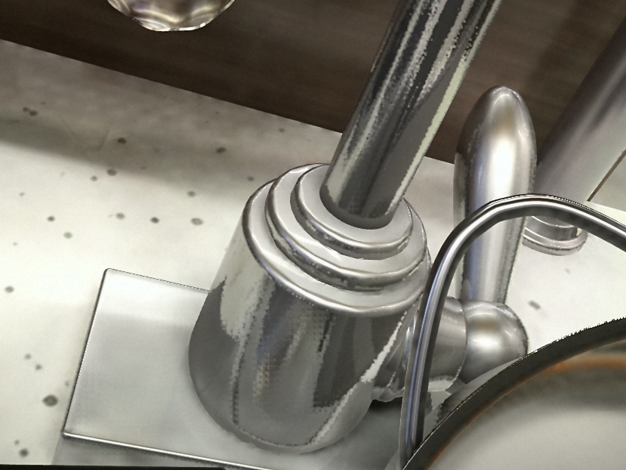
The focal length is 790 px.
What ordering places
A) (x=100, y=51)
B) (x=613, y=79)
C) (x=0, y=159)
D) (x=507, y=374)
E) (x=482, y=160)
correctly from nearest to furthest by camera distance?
(x=507, y=374) → (x=482, y=160) → (x=0, y=159) → (x=613, y=79) → (x=100, y=51)

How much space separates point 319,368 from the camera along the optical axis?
16.1 cm

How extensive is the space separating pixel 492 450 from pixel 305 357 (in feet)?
0.179

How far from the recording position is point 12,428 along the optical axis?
184 mm

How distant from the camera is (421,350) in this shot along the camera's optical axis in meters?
0.127

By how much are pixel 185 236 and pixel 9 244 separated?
5.1 centimetres

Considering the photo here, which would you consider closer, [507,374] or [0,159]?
[507,374]

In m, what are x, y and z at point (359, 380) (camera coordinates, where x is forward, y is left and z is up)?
(0.168, -0.010, -0.031)

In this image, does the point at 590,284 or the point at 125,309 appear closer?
the point at 125,309

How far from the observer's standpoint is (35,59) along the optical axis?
0.916 feet

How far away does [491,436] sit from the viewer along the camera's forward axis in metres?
0.183

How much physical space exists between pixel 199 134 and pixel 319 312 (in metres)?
0.145

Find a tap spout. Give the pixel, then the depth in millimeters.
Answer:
(405, 119), 137 millimeters

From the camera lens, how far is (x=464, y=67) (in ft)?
0.436

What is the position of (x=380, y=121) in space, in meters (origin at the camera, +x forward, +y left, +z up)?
(0.139, -0.012, 0.020)

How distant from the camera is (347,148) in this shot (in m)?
0.147

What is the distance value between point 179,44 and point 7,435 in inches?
6.05

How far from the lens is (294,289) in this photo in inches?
5.95
